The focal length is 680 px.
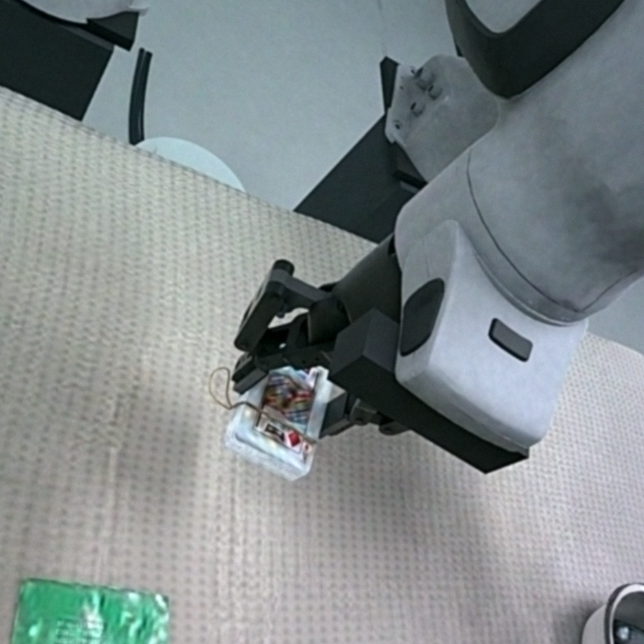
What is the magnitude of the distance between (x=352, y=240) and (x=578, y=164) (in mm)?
499

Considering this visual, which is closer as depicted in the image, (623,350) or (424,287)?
(424,287)

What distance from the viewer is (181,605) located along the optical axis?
0.450 m

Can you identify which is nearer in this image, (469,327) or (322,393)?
(469,327)

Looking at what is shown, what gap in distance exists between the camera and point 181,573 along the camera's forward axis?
460 millimetres

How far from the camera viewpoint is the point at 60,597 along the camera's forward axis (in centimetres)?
40.6

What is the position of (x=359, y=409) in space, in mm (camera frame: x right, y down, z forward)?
(22, 53, 408)

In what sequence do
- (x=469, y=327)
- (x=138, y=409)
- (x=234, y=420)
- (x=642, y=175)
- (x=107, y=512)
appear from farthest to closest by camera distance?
(x=138, y=409) > (x=107, y=512) > (x=234, y=420) > (x=469, y=327) > (x=642, y=175)

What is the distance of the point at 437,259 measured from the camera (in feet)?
0.898

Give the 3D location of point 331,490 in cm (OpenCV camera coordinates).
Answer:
(0.8, 14.3, 56.6)

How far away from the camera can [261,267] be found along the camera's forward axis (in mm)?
635

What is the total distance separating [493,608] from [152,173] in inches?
19.72

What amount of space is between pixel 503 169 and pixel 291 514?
0.356 metres

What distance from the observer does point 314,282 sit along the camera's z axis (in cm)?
66.8

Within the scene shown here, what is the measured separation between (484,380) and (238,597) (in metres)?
0.306

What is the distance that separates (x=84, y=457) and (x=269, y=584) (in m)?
0.166

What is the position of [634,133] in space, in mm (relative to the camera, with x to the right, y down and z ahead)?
(98, -59, 221)

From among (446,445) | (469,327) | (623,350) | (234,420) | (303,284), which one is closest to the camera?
(469,327)

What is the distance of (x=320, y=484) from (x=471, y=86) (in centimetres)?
49.7

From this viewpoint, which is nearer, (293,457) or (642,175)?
(642,175)

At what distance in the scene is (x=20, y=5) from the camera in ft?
2.007

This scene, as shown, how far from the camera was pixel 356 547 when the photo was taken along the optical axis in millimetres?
555

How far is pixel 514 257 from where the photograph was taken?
0.854 feet
